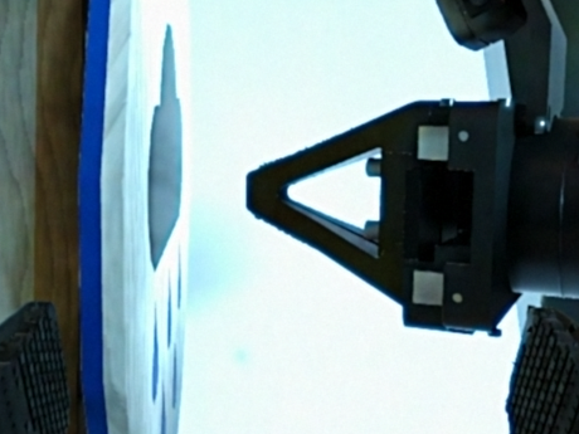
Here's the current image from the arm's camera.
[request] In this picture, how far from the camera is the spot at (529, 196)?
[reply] Close to 244 mm.
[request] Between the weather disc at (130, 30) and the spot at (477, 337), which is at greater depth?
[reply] Probably the spot at (477, 337).
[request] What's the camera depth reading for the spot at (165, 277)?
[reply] 171 mm from the camera.
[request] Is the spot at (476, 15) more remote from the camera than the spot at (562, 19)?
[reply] No.
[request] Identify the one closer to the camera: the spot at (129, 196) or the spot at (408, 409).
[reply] The spot at (129, 196) is in front.
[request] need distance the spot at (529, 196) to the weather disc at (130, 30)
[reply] About 162 mm, straight-line.
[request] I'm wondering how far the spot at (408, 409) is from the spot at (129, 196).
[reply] 468 mm or so.
